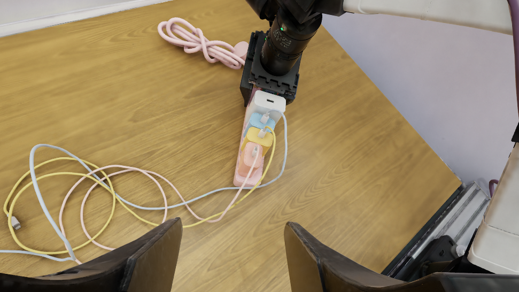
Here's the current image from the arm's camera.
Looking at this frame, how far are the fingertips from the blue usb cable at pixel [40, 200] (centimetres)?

22.3 cm

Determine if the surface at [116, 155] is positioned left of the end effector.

yes

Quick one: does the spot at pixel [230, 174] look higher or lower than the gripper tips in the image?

higher

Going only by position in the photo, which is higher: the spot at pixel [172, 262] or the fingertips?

the fingertips

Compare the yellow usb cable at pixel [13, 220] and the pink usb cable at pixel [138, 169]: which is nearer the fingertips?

the pink usb cable

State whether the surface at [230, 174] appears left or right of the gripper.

left

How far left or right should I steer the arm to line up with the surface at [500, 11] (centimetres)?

right 20.1 cm

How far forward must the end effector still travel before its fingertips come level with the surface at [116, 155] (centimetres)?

23.1 cm

